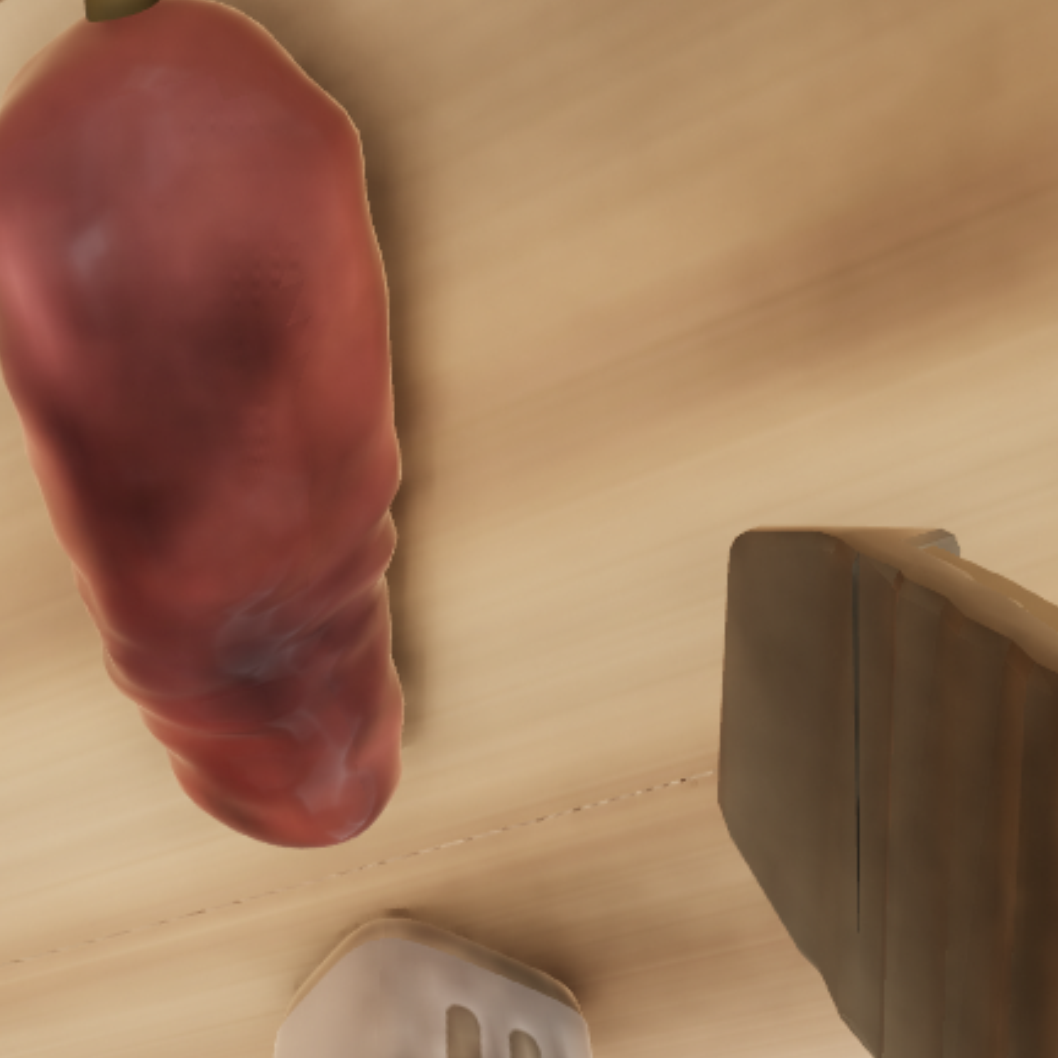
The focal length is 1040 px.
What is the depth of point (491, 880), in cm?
20.4
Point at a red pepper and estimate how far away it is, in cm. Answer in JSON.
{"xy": [202, 241], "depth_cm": 9.9}
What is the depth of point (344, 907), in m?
0.211
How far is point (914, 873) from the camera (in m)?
0.065
